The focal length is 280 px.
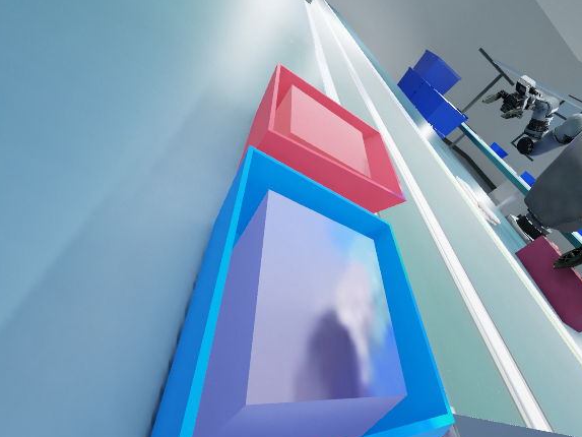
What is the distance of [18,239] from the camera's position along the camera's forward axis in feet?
0.435

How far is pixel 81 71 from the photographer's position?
0.725 ft

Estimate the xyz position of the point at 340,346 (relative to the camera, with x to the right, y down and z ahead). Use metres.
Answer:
(0.021, 0.051, 0.115)

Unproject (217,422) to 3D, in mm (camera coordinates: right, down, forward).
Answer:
(-23, 67, 98)

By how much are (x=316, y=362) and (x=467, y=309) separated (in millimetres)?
296

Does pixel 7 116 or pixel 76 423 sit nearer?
pixel 76 423

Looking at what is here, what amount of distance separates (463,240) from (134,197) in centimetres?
49.7

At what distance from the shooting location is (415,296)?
275mm

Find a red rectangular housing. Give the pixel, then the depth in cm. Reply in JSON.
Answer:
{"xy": [578, 316], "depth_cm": 46.2}

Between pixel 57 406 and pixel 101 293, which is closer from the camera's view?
pixel 57 406

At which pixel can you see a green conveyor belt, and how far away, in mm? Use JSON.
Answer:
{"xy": [533, 347], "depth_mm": 350}

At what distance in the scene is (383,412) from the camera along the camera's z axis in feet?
0.387

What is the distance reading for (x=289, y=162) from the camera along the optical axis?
0.681 feet

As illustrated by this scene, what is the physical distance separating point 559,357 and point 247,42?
698 millimetres

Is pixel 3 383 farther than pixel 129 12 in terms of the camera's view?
No

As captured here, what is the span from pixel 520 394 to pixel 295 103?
355mm

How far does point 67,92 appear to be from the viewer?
0.657 feet

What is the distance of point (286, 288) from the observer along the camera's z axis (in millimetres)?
119

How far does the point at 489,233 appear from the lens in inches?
23.80
